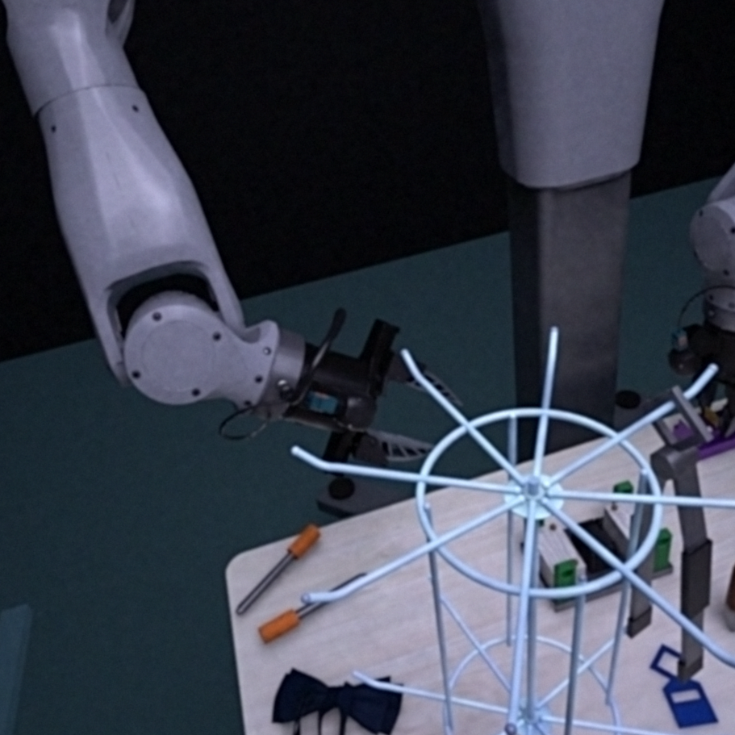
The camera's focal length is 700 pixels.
Query: Tell me by how much point (722, 354) is farther from the camera than the dark navy bow tie at (385, 703).
Result: 0.097 m
Query: For the wire display stand at (546, 503) and the blue slotted plate at (694, 707), which is farther from the camera?
Result: the blue slotted plate
Query: depth of point (712, 627)
Result: 0.658 m
Query: Estimate depth: point (340, 357).
Result: 0.594 m
